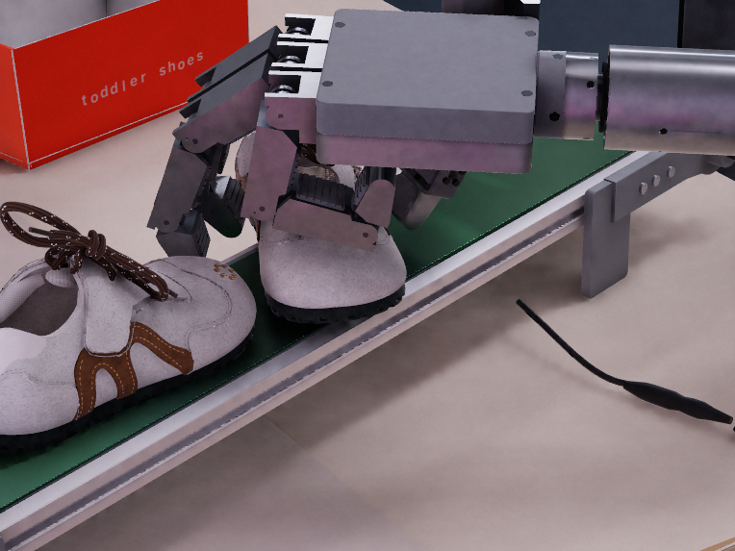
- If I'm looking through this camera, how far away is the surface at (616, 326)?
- 1.19 m
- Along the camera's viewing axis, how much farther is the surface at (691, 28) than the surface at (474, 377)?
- 0.60 m
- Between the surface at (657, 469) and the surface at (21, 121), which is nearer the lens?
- the surface at (657, 469)
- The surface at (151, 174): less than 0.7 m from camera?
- no
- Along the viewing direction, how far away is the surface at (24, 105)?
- 1.37 m
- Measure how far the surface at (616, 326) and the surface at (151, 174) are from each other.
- 0.35 m
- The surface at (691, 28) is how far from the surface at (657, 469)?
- 0.76 m
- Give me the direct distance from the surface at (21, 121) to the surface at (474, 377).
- 0.40 m
